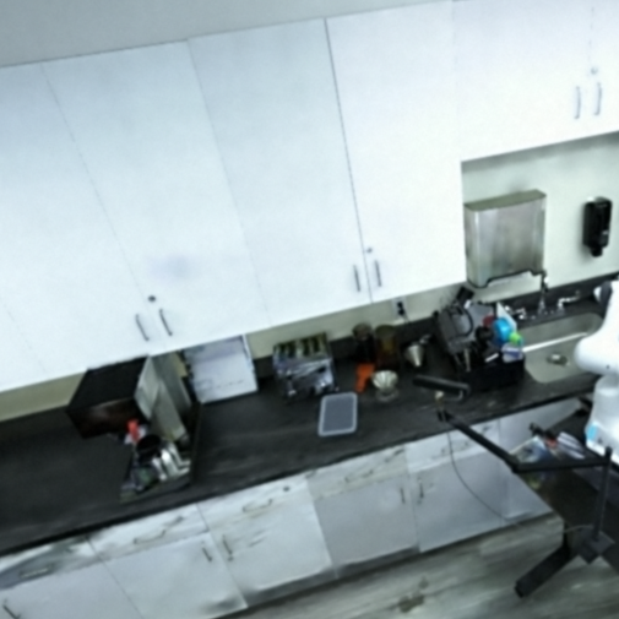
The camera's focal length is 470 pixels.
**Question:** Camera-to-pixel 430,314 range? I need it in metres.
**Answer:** Looks like 2.26 m.

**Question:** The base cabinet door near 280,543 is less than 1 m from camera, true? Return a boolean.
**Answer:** false

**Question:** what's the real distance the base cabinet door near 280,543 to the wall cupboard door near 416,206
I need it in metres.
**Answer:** ~1.48 m

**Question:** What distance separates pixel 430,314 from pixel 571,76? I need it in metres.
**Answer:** Roughly 1.20 m.

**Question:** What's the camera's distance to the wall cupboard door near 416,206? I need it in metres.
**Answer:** About 1.63 m.

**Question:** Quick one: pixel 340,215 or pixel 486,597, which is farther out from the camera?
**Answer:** That would be pixel 486,597.

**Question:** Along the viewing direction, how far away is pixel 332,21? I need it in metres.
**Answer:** It's 1.33 m away.

